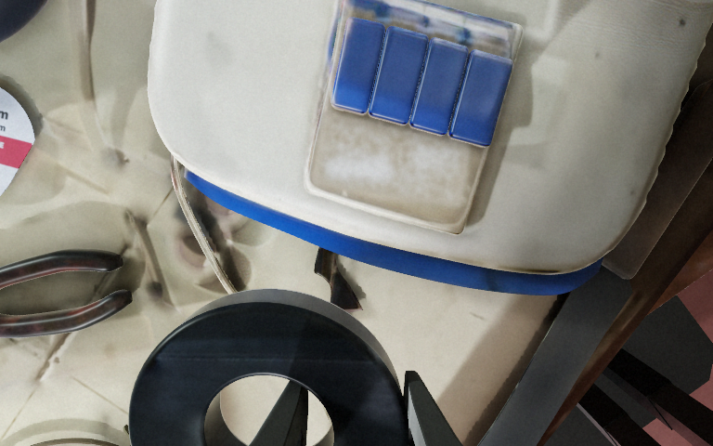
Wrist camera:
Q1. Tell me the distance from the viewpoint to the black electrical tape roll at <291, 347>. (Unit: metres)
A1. 0.121

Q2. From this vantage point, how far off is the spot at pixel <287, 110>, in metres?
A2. 0.218

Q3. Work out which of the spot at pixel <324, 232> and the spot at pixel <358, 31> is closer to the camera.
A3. spot at pixel <358, 31>

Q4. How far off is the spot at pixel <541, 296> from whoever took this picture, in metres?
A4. 0.284

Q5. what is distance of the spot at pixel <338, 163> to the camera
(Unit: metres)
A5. 0.216

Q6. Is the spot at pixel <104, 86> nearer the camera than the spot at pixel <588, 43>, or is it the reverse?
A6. spot at pixel <588, 43>

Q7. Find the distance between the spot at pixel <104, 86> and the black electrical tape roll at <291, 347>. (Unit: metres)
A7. 0.228

